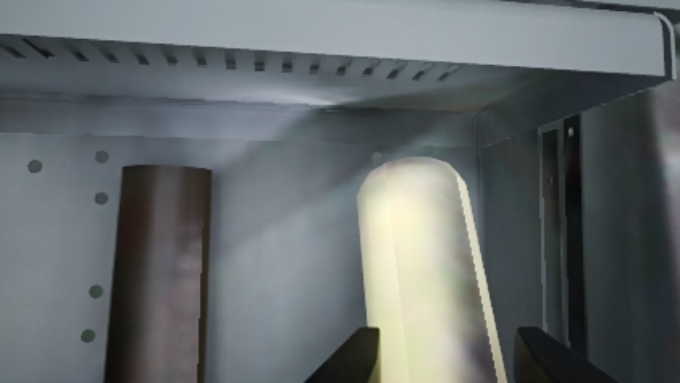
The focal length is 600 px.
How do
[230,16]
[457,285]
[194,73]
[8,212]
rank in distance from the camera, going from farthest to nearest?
[8,212], [194,73], [457,285], [230,16]

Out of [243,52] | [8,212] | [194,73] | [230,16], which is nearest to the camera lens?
[230,16]

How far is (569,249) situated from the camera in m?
0.161

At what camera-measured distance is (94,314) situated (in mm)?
193

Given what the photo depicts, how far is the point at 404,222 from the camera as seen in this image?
0.418 ft

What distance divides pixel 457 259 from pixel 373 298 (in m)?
0.019

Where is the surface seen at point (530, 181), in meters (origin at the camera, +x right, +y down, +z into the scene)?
(0.056, -0.003, 0.170)

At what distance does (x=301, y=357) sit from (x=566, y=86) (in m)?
0.119

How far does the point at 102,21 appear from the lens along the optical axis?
0.093 metres

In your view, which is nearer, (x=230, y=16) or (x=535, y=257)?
(x=230, y=16)

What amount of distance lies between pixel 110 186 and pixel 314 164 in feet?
0.209

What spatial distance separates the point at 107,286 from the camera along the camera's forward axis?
19.4 centimetres

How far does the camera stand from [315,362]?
20.0cm

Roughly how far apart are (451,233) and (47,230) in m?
0.131

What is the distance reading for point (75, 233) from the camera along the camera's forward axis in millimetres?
194

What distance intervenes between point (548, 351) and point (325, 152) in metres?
0.119

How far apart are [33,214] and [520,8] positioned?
0.521 ft

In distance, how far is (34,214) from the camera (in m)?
0.193

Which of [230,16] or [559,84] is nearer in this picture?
[230,16]

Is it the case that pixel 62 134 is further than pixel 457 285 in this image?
Yes

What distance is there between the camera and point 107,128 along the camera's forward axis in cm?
19.5

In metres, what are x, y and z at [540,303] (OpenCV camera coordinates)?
(0.056, 0.031, 0.164)

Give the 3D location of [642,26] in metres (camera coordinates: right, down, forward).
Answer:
(0.056, -0.030, 0.104)
